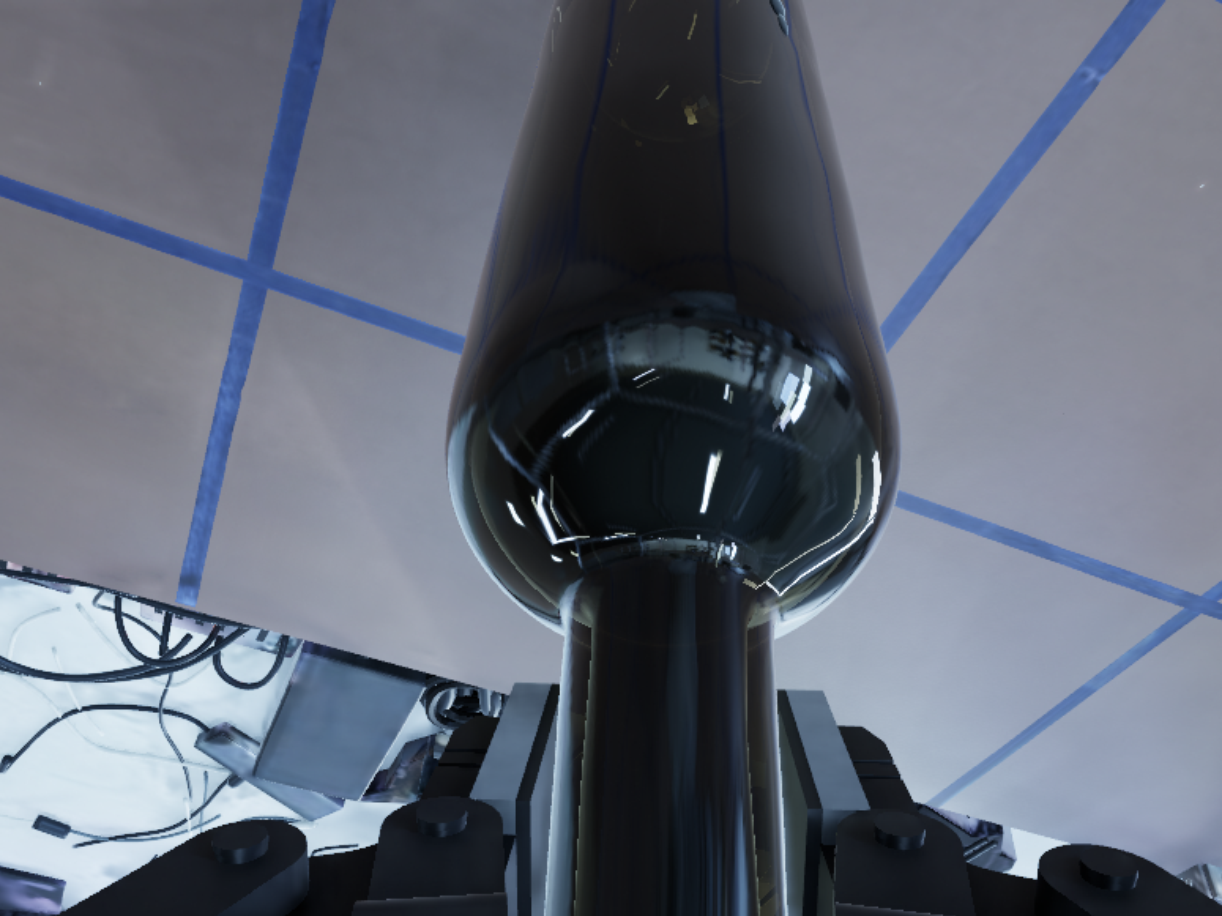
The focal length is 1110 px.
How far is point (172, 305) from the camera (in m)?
0.45
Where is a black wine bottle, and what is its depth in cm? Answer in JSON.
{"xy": [628, 368], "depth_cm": 14.5}
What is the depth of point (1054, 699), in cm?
63.4
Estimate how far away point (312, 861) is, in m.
0.11
